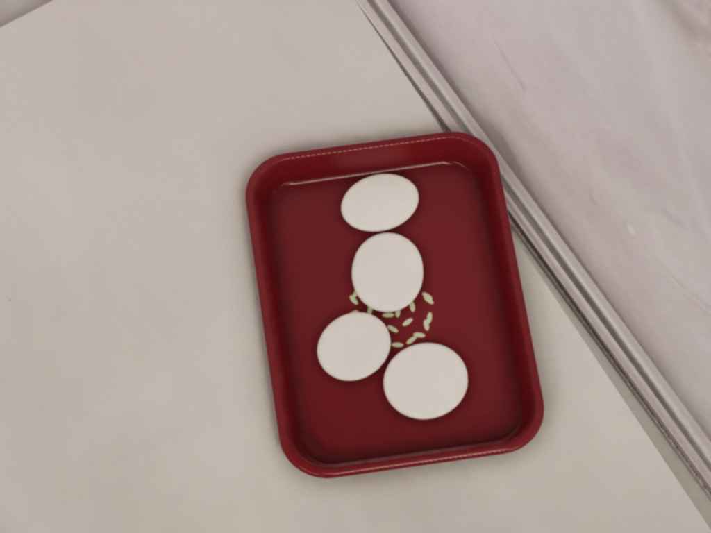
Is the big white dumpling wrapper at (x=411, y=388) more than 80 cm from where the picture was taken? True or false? True
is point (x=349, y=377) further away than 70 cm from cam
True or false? True
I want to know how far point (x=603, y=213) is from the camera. 142 cm
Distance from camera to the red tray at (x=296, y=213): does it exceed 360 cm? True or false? False
